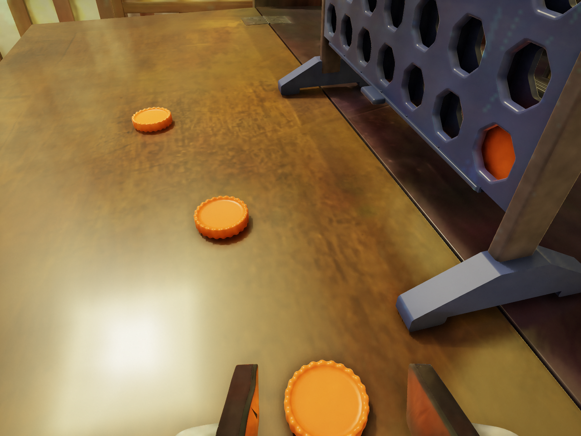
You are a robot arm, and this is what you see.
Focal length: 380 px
In the camera picture, the jaws need to travel toward the orange disc at (x=325, y=388) by going down.
In the gripper's forward direction, the gap from the tips to the orange disc at (x=325, y=388) measures 1.8 cm.
Before approaching the spot at (x=70, y=257), the arm must first move 13.4 cm left and 2.3 cm up.
For the TCP to aim directly at the spot at (x=203, y=175), the required in-plane correction is 7.4 cm left and 6.4 cm up.
The spot at (x=8, y=339) lies roughly 14.6 cm from the fingertips.
